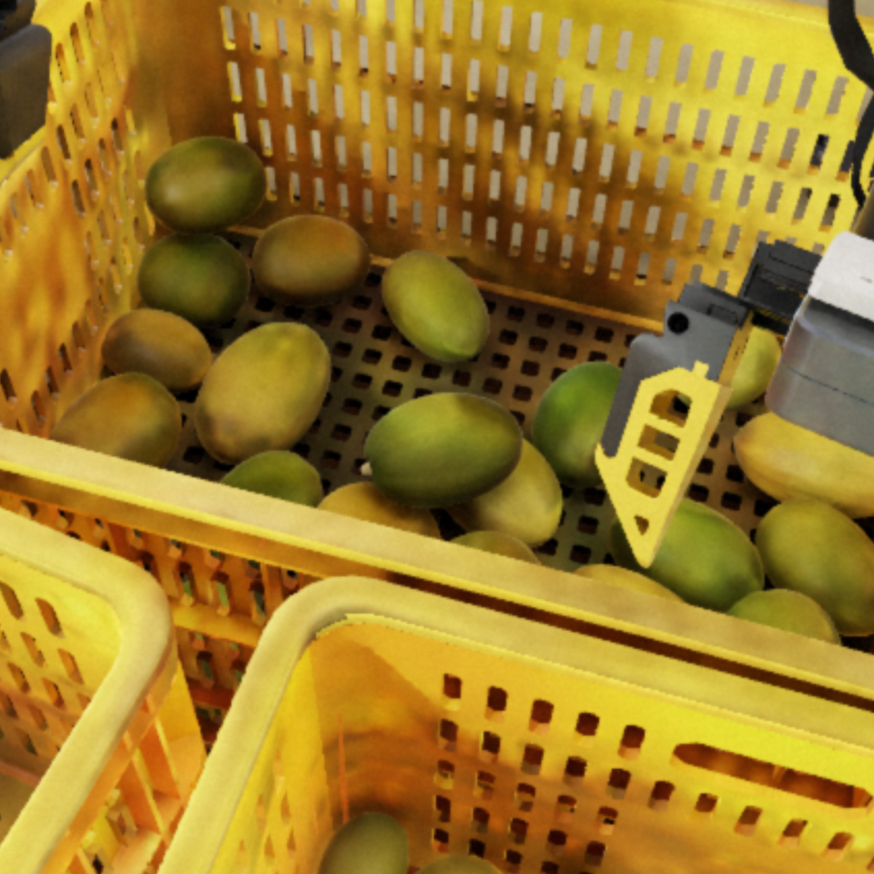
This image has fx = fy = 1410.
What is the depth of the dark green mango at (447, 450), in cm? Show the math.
True size ≈ 8.1 cm
Edges: (364, 450), (522, 450)
Size in pixels = 522 − 364 = 158 px
Distance = focal length × true size / size in pixels = 1410 × 8.1 / 158 = 72.3 cm
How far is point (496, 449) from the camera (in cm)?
70.7
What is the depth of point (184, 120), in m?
0.838
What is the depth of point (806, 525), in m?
0.731
